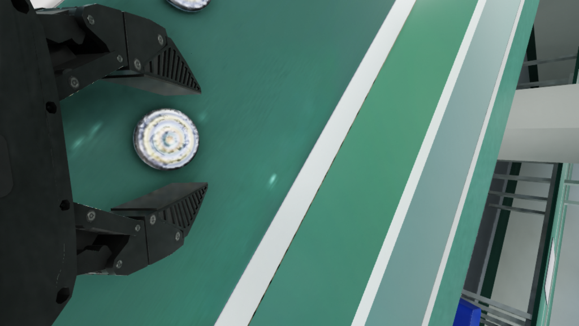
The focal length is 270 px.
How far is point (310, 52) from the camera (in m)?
0.30
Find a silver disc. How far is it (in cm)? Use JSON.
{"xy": [174, 135], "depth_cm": 20.6}
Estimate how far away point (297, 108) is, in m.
0.30
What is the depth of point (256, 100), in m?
0.26
